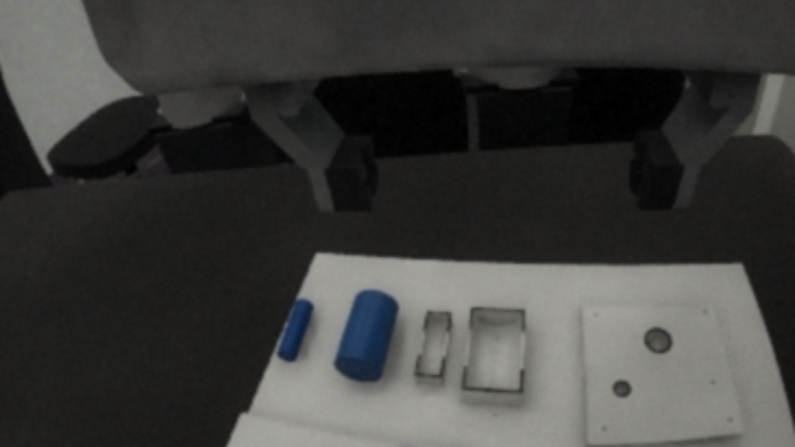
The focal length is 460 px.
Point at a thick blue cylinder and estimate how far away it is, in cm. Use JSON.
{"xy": [373, 343], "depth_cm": 28.8}
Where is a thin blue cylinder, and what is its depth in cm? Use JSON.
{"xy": [301, 323], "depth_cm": 33.0}
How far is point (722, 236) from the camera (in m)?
0.348
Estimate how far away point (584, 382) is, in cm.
26.1
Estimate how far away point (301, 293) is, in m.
0.371
